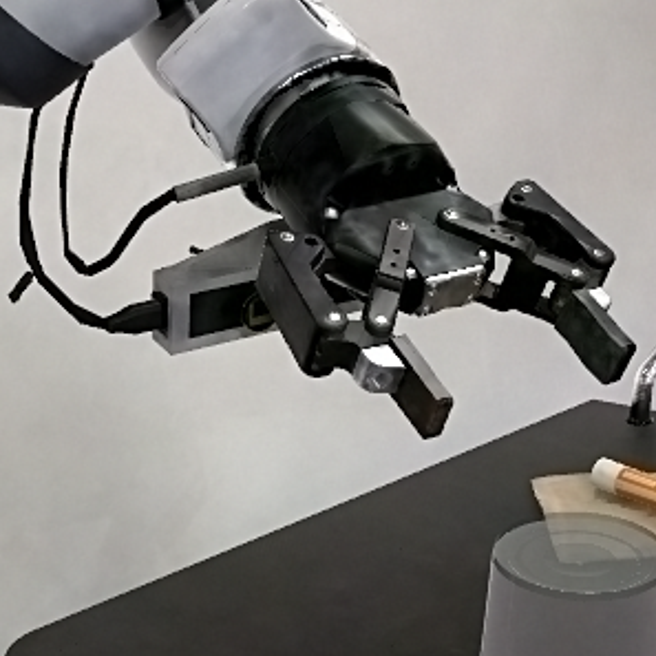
- For this image, determine the depth of the orange marker at [652, 489].
A) 23.7 cm
B) 44.2 cm
C) 82.4 cm
- C)
- Camera-to-surface at [343, 559] range?
A) 116.5 cm
B) 35.9 cm
C) 53.2 cm
D) 78.7 cm
- D)
- Tell me the distance between the camera and the surface at [533, 352].
A) 106.9 cm
B) 231.3 cm
- B)
- What distance is the surface at [336, 89] from the camera at?
A) 31.8 cm
B) 61.5 cm
C) 118.9 cm
- B)
- Could you check if the surface at [308, 96] is closer to the camera than 30 cm?
A) No
B) Yes
- A)
- how far away is the surface at [177, 221] from the camera in this shot
A) 96.6 cm
B) 163.4 cm
- B)
